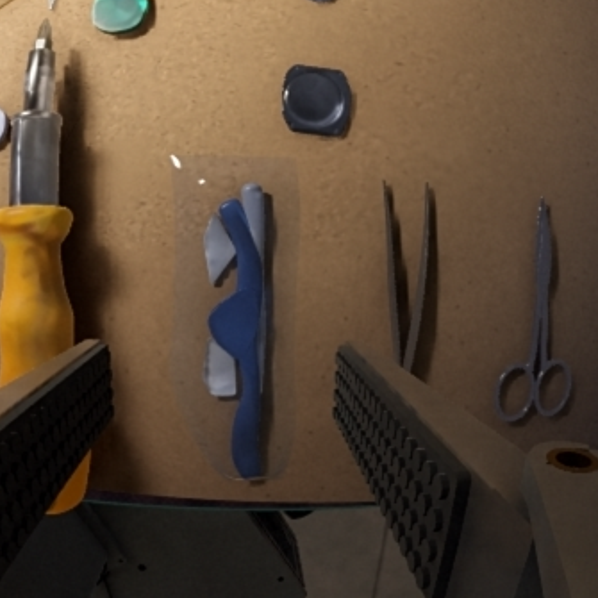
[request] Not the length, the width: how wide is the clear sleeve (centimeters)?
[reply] 4.2cm
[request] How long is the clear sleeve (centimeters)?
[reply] 11.5cm
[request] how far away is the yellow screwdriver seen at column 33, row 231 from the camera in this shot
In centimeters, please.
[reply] 14.0cm
